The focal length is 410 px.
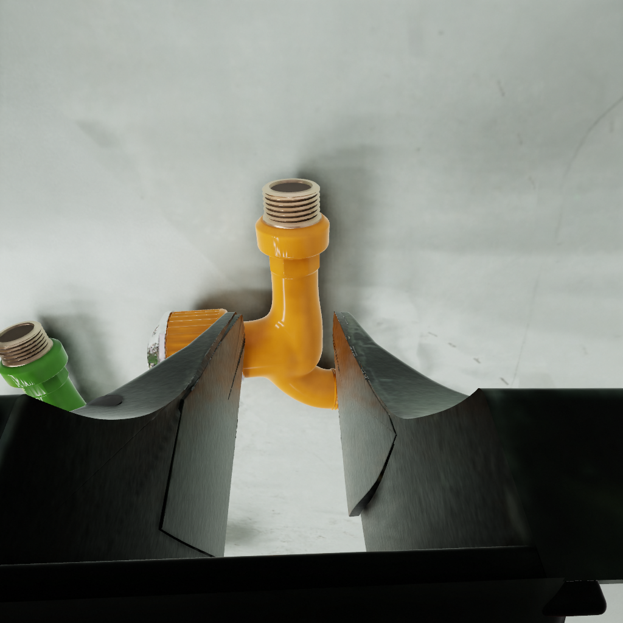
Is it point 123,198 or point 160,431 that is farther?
point 123,198

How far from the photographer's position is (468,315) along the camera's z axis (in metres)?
0.186

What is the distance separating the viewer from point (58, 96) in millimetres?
149

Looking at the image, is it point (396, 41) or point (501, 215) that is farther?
point (501, 215)

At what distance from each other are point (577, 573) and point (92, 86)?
0.590 feet

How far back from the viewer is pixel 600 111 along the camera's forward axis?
0.140 m

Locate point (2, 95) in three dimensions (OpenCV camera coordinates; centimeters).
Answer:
(-11.2, -7.8, 15.0)

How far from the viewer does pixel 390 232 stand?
16.8 cm

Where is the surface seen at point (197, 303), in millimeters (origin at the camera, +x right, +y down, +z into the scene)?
(-53, -4, 192)

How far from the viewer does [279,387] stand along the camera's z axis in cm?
18.9

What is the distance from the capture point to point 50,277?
0.190m

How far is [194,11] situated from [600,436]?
158mm

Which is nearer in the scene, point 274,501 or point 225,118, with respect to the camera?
point 225,118

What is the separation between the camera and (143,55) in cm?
14.0

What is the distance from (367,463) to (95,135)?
0.151m

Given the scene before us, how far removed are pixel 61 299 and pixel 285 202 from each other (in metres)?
0.127

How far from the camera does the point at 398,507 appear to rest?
2.64 inches
